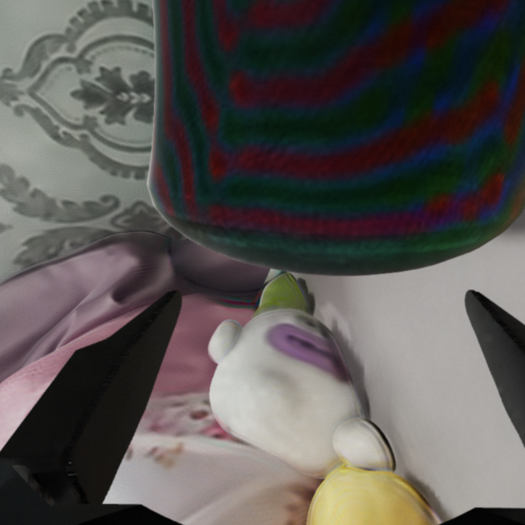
Q1. Work out how far the gripper fingertips are from the white plush toy at pixel (300, 409). (Unit: millimeters)
A1. 217 mm.

Q2. In the gripper frame, what is the left/right and up/down move toward the spot at pixel (291, 504)? (Unit: millimeters)
A2. Left: 21 mm and down: 252 mm.

Q3. Determine if the end effector, advanced 30 mm along its pointing direction, would still be short of the spot at pixel (291, 504). Reply YES or NO.
A3. YES.

